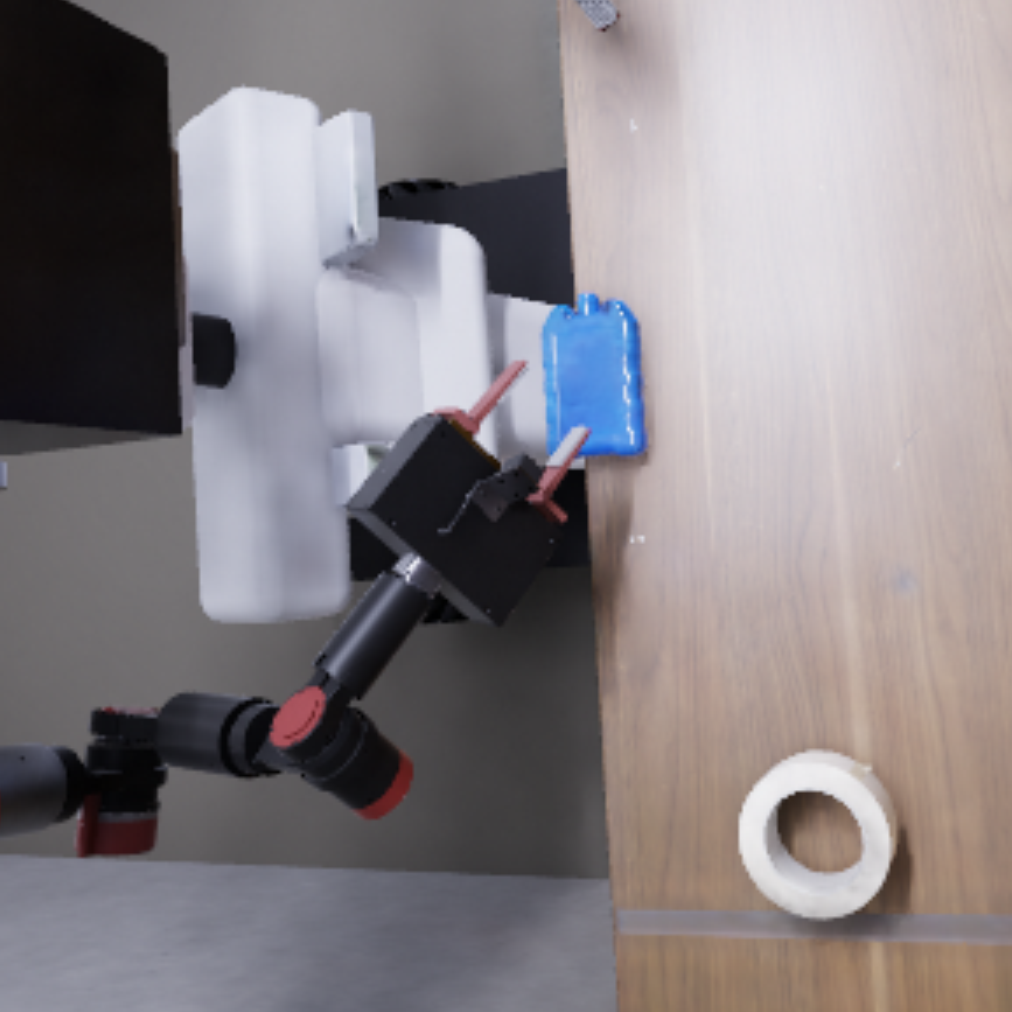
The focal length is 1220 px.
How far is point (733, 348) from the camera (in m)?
1.03
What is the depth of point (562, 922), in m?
1.74
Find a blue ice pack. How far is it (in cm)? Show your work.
Position in the image: (597, 355)
Opposite edges: (588, 294), (597, 454)
Span in pixels = √((597 − 588)² + (454 − 294)²) = 160 px
Physical span ≈ 13.8 cm
Distance = focal length × physical span ÷ span in pixels = 1220 × 13.8 ÷ 160 = 105.2 cm
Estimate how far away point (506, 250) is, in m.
1.73
